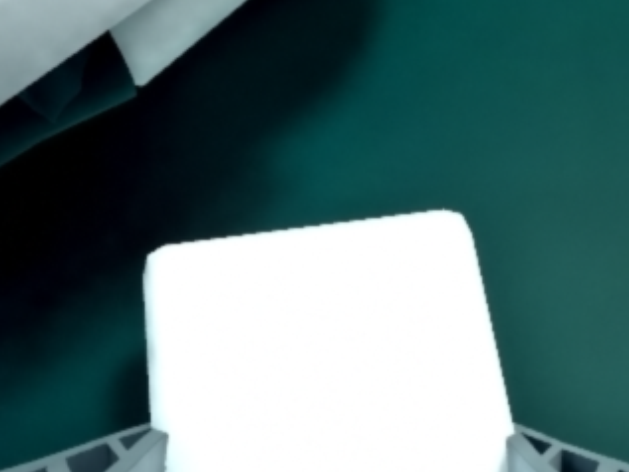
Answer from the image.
How far off is pixel (x=129, y=361) from whoever took this picture, in centimetres? Digits only. 13.9
Find the depth of pixel (x=616, y=213). Use centimetres. Digits only. 14.7
Compute the depth of pixel (x=30, y=177) in camera coordinates. Use centimetres. Digits only. 15.3
depth of pixel (x=340, y=381)
Use centimetres. Digits only. 10.9
Depth reading at pixel (x=86, y=373), in centimetres? Digits only. 13.9
please estimate depth for pixel (x=30, y=365)
Use centimetres. Digits only. 13.9
Calculate the distance from pixel (x=86, y=373) to pixel (x=30, y=177). Use centimetres. Digits only. 3.5
What distance is pixel (x=245, y=219) from the camera at, in centimetres? Digits only. 14.8
